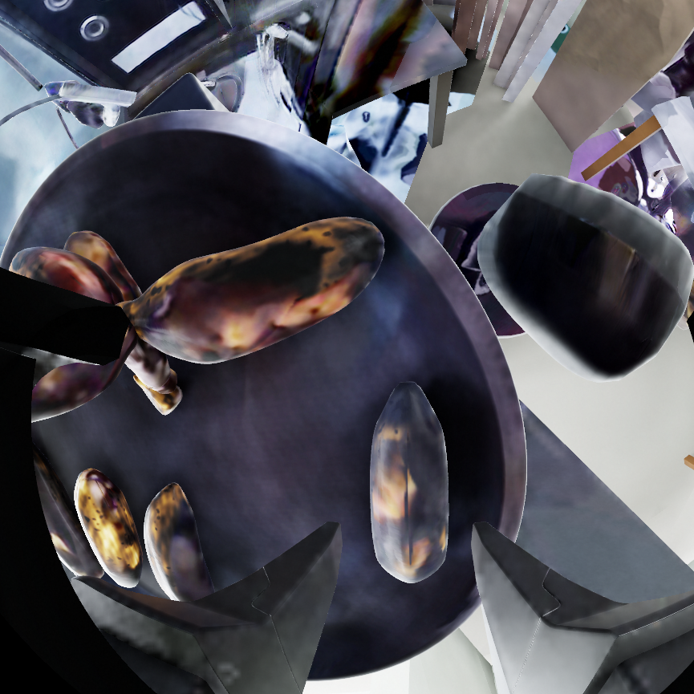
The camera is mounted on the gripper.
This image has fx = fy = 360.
| the speckled elongated food near (116, 518) camera range | 6 inches |
| the spot at (156, 500) distance to camera | 5 inches |
| range to the black rounded slab near (610, 260) | 10 inches |
| larger camera distance the spot at (138, 347) or the elongated brown food near (178, 582) | the elongated brown food near (178, 582) |
| depth of the elongated blotchy food near (416, 475) | 4 inches |
